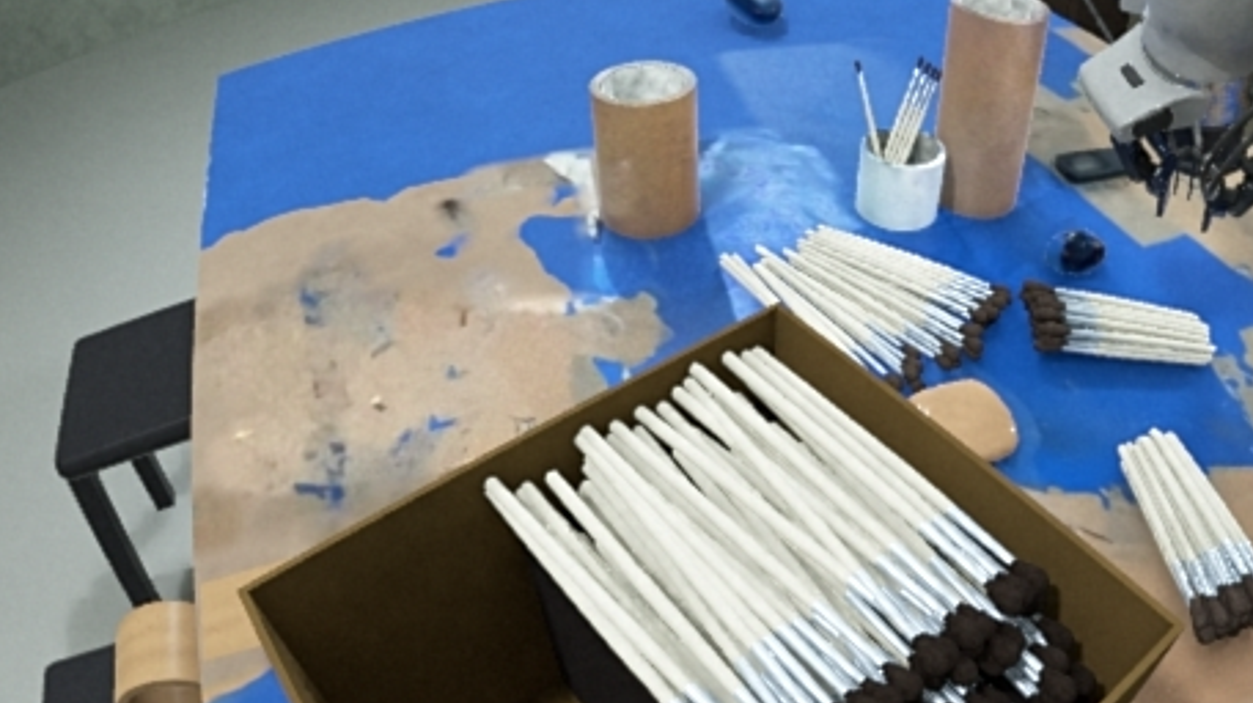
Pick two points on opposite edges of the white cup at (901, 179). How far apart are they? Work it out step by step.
Actual size ≈ 8.3 cm
Opposite edges: (857, 179), (942, 179)
Size in pixels = 942 − 857 = 85 px
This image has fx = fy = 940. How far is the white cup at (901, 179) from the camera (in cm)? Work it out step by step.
Depth = focal length × actual size / size in pixels = 940 × 8.3 / 85 = 91.8 cm
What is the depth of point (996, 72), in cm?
79.1
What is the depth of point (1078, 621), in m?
0.40
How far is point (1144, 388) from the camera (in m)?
0.74
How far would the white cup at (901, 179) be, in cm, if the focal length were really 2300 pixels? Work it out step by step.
Depth = focal length × actual size / size in pixels = 2300 × 8.3 / 85 = 224.6 cm
